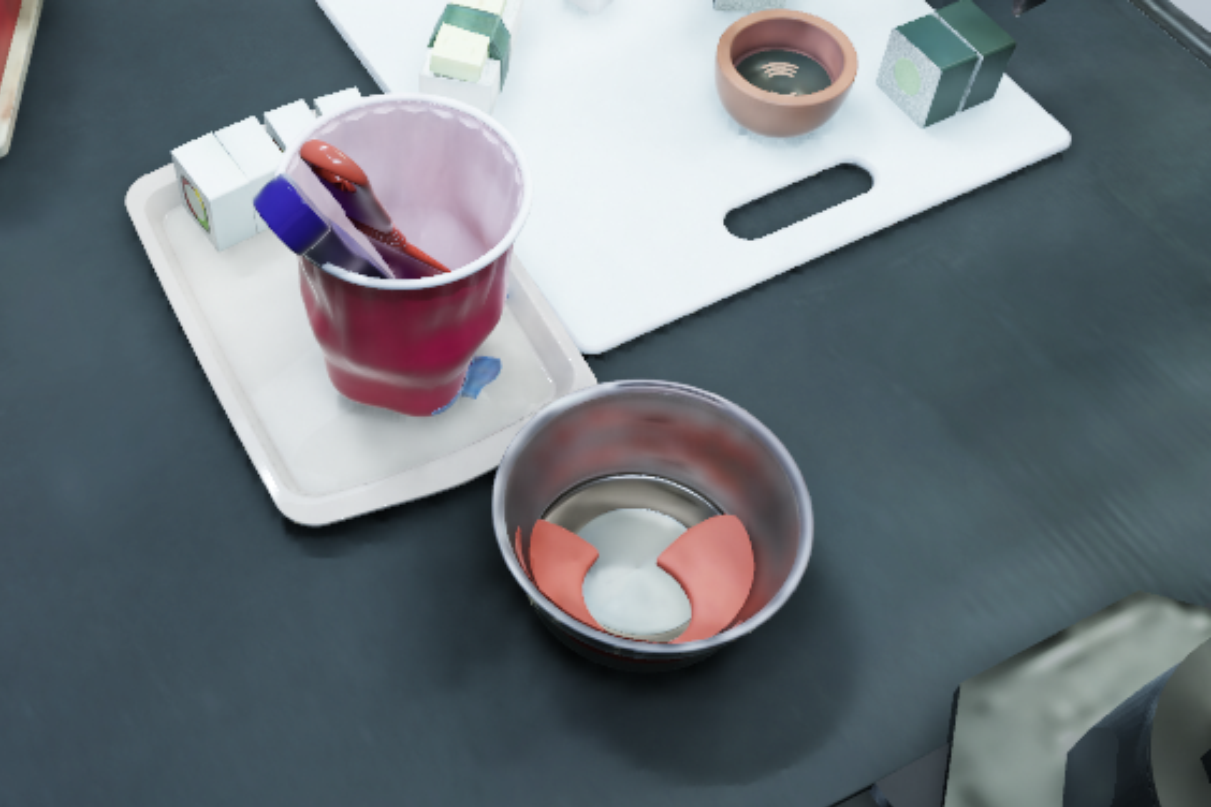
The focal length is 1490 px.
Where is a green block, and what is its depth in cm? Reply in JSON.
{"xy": [932, 67], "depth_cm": 69.9}
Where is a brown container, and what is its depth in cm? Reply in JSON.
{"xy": [774, 67], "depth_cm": 73.6}
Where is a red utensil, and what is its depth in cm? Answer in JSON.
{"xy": [361, 194], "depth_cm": 49.0}
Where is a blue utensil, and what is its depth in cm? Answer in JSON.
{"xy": [321, 247], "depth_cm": 53.8}
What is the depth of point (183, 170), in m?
0.68
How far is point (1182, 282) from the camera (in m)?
0.68
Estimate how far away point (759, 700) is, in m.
0.57
